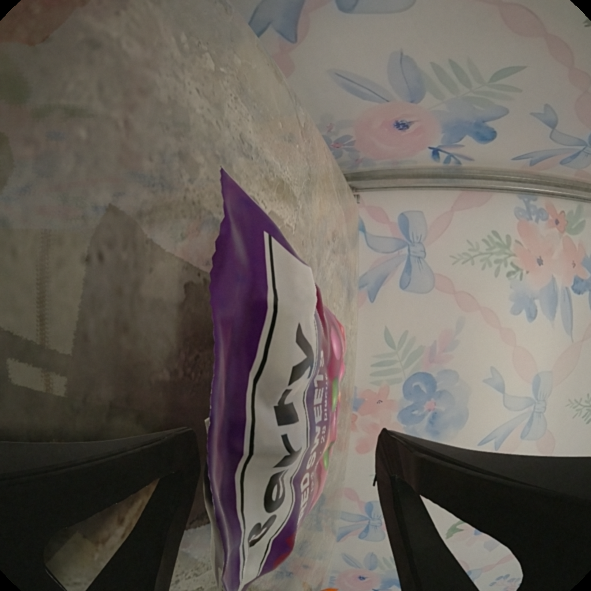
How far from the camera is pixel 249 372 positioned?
2.46 inches

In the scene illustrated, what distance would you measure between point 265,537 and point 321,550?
38.1cm

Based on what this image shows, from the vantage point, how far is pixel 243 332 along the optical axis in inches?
2.45

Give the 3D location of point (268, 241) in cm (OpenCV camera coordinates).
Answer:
(-0.7, -1.4, 7.0)

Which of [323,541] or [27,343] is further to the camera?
[323,541]

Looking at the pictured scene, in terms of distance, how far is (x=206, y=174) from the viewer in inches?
3.43

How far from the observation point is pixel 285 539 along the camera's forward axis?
0.237 ft

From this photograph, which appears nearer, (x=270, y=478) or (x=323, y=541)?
(x=270, y=478)

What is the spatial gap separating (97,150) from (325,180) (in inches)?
8.30

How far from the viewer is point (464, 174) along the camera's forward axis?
0.37m

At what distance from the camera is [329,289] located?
248 millimetres

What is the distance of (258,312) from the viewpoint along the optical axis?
6.4 centimetres

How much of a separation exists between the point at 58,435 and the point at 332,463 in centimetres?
33.4

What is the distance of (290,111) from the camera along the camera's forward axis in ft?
0.51

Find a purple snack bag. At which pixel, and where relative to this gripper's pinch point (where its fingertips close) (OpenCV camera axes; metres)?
(281, 433), offset (-0.002, -0.010, -0.005)

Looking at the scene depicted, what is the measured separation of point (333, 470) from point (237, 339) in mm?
342

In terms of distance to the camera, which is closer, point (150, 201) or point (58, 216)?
point (58, 216)

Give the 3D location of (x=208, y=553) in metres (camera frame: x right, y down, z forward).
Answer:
(-0.037, 0.111, 0.079)
